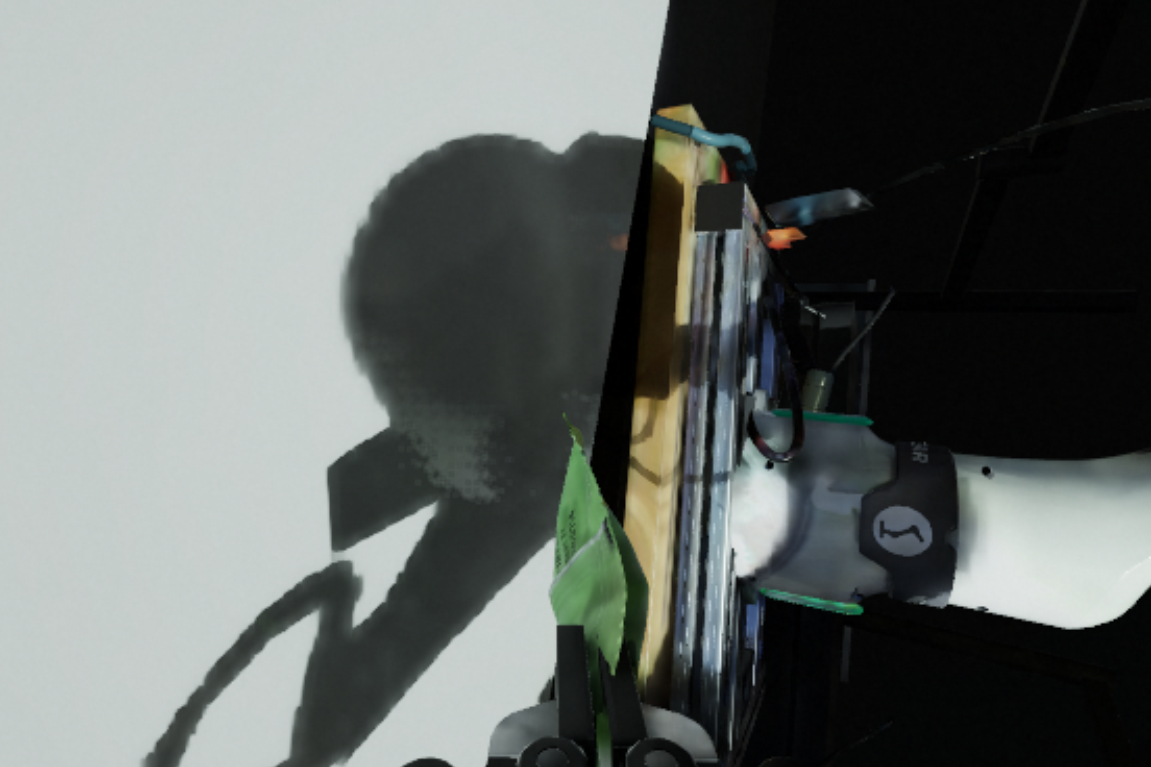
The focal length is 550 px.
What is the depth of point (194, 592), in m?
0.126
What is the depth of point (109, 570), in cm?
11.1
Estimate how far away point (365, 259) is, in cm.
16.3
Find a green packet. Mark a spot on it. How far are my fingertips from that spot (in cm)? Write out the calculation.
Where the fingertips would meet: at (589, 661), depth ≈ 13.7 cm
Green packet: at (591, 532), depth ≈ 15.6 cm
Ahead = object depth − fingertip depth = 15.6 − 13.7 = 1.9 cm
Right of the fingertips ≈ 0.2 cm
Down from the fingertips ≈ -2.6 cm
Total distance = √(ahead² + right² + down²) = √(1.9² + 0.2² + (-2.6)²) = 3.2 cm
